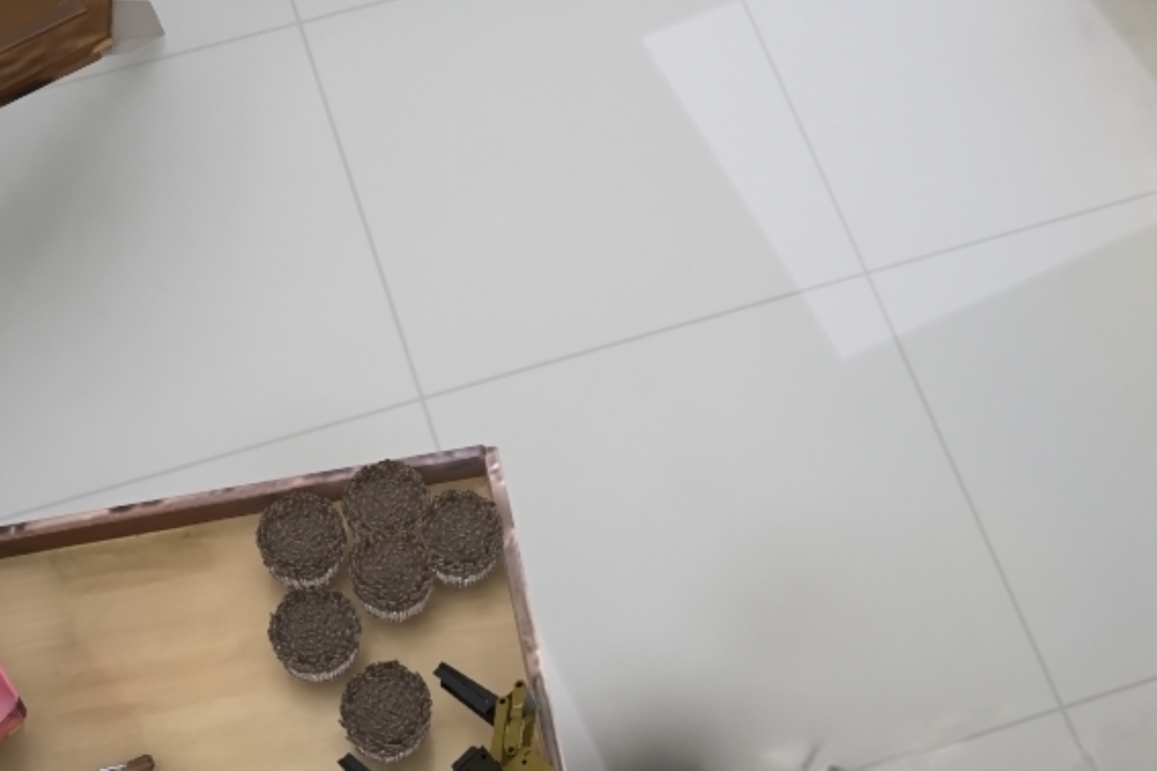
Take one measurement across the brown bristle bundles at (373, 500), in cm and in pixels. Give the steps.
Physical span ≈ 7.2 cm
Edges: (343, 500), (430, 500)
Span in the image = 430 - 343 = 87 px
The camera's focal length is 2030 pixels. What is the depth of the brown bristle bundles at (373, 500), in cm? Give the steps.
Depth = focal length · physical span / span in the image = 2030 · 7.2 / 87 = 168.0 cm
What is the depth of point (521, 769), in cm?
149.4
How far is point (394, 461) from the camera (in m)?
1.692
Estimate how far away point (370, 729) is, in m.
1.586
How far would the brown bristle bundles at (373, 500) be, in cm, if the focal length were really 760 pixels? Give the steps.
Depth = focal length · physical span / span in the image = 760 · 7.2 / 87 = 62.9 cm
